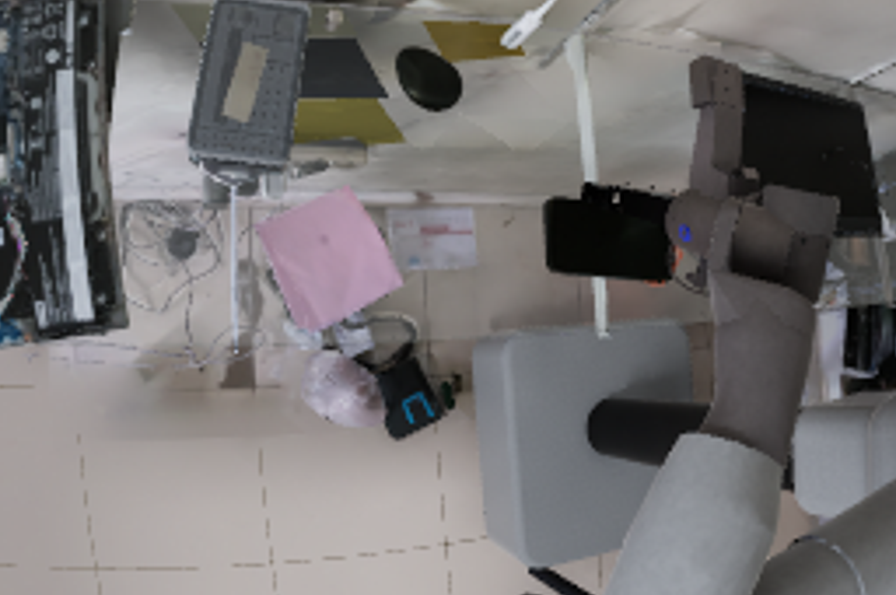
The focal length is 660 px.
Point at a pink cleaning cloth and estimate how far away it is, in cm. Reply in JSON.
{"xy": [323, 274], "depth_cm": 58.9}
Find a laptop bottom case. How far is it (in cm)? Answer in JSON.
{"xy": [40, 71], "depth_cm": 49.0}
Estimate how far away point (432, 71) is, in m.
0.640
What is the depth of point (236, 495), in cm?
127.3
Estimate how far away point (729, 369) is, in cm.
40.8
